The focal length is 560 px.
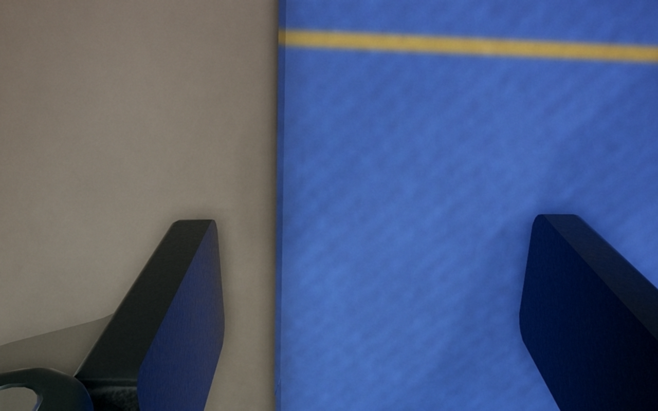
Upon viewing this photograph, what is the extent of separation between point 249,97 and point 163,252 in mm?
32

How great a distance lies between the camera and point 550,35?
84mm

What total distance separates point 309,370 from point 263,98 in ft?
0.166

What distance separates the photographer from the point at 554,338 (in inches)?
3.01

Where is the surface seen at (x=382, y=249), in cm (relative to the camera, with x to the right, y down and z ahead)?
(0.9, 0.8, 9.6)

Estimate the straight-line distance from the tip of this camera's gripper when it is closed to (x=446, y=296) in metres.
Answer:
0.018

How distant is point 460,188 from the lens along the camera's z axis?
92 mm

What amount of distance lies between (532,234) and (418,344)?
0.104 feet

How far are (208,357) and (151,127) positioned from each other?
0.128 ft

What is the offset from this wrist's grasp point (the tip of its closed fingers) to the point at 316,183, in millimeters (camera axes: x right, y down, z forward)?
(-9, -14, 1)

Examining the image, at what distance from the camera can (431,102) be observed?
87mm

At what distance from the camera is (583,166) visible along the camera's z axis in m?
0.091

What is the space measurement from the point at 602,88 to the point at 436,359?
5.5 cm

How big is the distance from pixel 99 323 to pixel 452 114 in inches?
2.29

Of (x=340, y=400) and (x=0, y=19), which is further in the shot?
(x=340, y=400)

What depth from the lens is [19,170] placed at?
0.095 m

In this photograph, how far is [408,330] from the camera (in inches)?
4.01

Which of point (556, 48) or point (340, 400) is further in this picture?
point (340, 400)

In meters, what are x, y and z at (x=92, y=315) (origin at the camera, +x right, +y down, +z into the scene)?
(-0.045, 0.021, 0.106)

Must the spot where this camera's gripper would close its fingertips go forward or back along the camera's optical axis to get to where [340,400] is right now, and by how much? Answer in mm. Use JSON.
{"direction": "forward", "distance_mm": 17}

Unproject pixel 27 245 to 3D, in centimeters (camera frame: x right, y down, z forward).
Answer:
(-5.4, 0.7, 10.0)

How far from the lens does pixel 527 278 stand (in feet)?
0.286

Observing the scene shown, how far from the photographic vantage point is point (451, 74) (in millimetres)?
85

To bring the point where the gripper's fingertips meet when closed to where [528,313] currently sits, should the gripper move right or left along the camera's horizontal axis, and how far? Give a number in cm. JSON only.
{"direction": "right", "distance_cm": 2.4}
